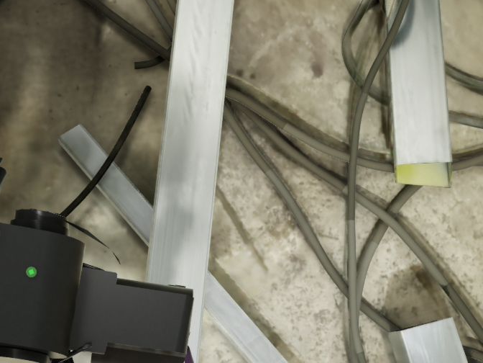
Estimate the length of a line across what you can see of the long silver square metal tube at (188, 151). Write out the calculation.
Real span ≈ 5.2 cm
Endpoints: (159, 149), (219, 155)
Span in pixels = √((219 - 159)² + (155 - 149)²) = 60 px
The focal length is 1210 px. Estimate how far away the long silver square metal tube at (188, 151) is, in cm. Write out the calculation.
Depth = focal length × real span / span in pixels = 1210 × 5.2 / 60 = 104.9 cm
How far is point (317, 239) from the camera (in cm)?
111.4
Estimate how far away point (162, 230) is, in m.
1.014
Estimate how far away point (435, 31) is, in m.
1.116
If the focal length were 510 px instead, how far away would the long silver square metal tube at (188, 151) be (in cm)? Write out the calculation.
Depth = focal length × real span / span in pixels = 510 × 5.2 / 60 = 44.2 cm
